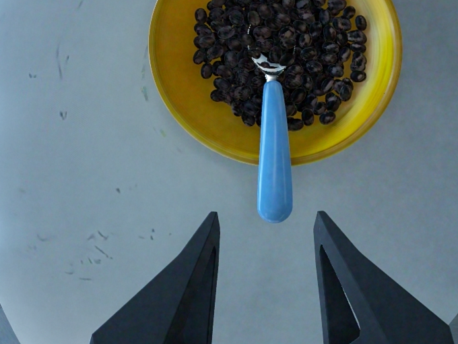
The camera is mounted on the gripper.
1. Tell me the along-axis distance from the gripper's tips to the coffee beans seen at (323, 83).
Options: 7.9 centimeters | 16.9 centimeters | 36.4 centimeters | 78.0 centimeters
7.9 centimeters
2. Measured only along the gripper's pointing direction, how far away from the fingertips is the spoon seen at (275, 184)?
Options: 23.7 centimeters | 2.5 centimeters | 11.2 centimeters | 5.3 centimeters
2.5 centimeters
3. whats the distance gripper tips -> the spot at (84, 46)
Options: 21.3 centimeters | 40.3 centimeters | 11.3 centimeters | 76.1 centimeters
21.3 centimeters
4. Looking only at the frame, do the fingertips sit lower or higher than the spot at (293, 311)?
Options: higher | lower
higher
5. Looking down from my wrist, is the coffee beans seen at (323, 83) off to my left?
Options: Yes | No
No
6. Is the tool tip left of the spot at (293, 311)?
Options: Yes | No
Yes
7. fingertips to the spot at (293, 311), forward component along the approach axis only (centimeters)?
1.8 centimeters
